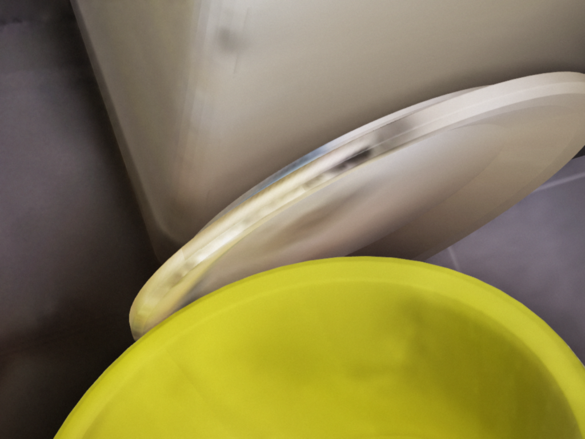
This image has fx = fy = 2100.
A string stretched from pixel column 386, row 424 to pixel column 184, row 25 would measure 0.32 m.
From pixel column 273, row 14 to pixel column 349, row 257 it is 0.23 m.
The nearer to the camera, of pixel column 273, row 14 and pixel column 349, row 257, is pixel column 273, row 14.
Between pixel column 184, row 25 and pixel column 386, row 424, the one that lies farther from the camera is pixel column 386, row 424.
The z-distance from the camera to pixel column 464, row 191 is 1.35 m.
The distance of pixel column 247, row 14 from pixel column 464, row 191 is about 0.38 m.
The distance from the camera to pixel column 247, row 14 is 1.01 m.
